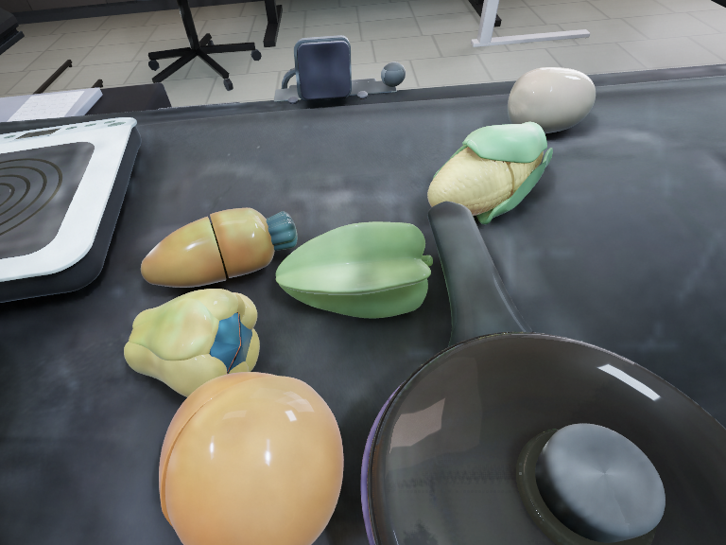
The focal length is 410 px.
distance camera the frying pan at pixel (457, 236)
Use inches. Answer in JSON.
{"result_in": 8.3}
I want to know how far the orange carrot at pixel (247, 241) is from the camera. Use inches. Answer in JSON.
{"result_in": 8.2}
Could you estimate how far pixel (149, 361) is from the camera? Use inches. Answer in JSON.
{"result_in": 6.4}
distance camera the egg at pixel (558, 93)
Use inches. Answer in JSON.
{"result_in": 11.3}
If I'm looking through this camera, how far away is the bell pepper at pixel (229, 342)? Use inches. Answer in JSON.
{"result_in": 6.3}
